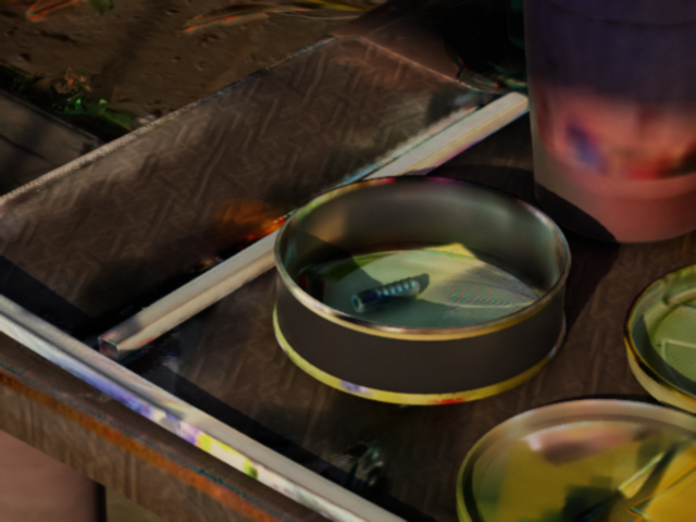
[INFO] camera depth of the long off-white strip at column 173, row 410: 109.8cm
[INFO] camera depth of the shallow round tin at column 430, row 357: 111.3cm
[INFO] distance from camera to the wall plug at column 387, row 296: 118.0cm
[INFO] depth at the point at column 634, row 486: 107.1cm
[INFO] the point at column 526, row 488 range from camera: 106.8cm
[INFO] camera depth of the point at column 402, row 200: 122.1cm
